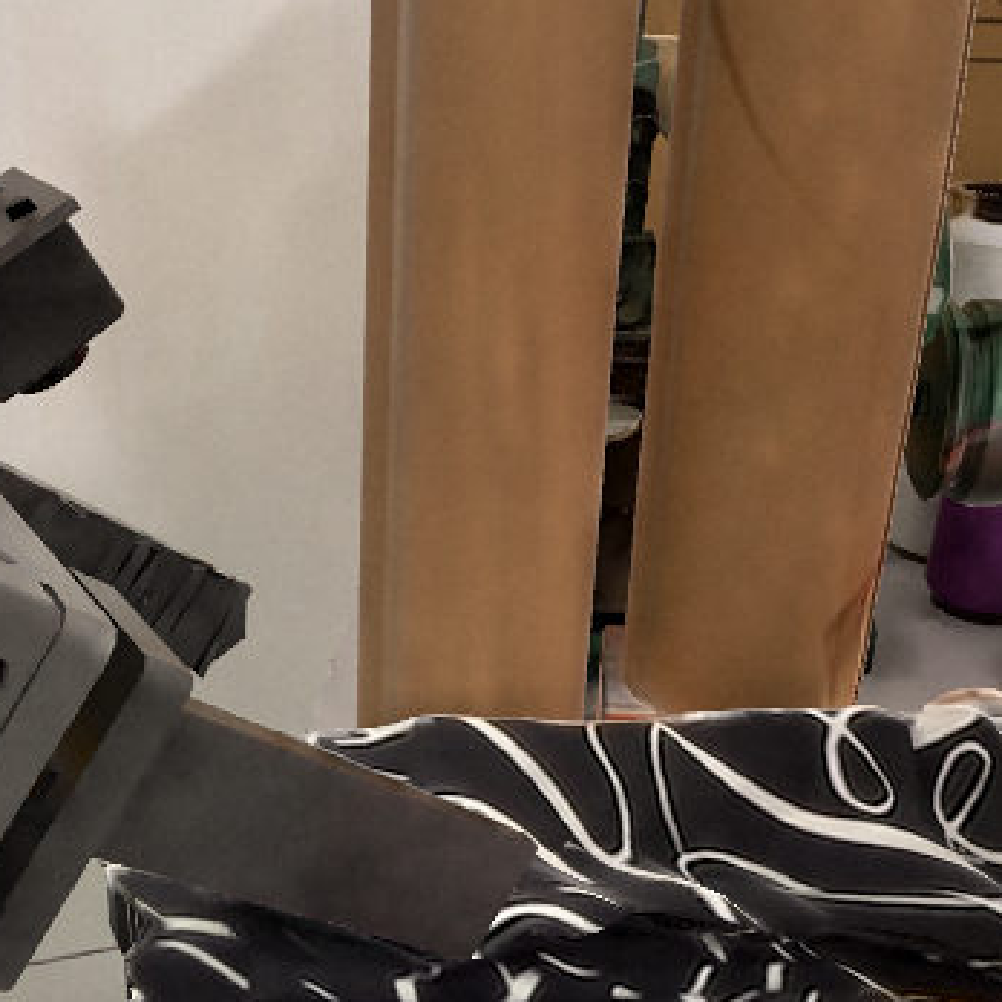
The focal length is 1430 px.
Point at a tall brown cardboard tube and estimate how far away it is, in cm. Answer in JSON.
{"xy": [459, 125], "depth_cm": 35.4}
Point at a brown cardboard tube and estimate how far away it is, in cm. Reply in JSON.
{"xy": [764, 551], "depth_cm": 40.3}
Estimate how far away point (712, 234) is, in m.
0.385
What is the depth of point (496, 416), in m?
0.378
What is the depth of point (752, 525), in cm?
40.2
